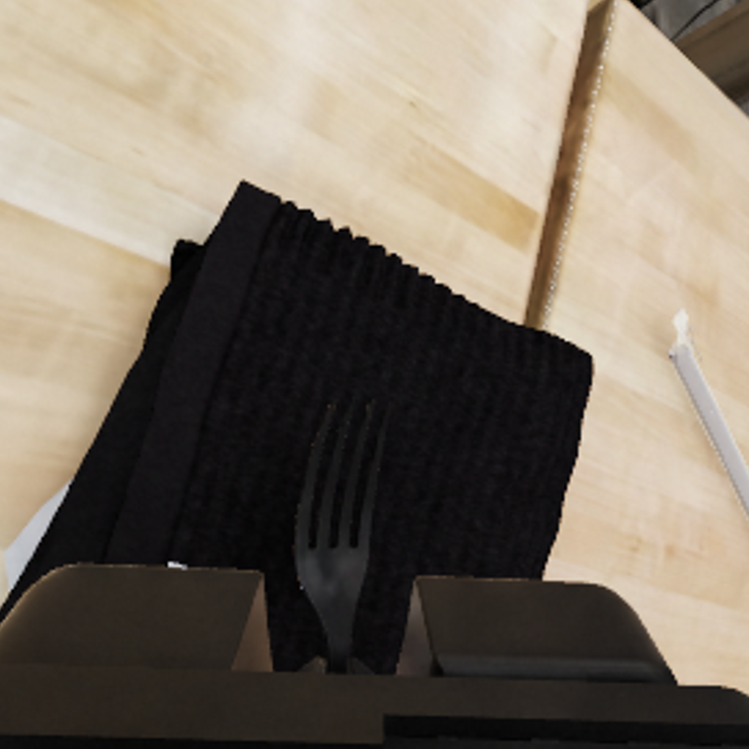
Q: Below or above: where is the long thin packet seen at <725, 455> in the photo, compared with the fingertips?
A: above
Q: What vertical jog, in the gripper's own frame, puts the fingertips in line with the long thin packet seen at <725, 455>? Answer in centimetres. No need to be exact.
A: down by 5 cm
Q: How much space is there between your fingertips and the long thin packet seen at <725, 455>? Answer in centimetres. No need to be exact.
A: 31 cm
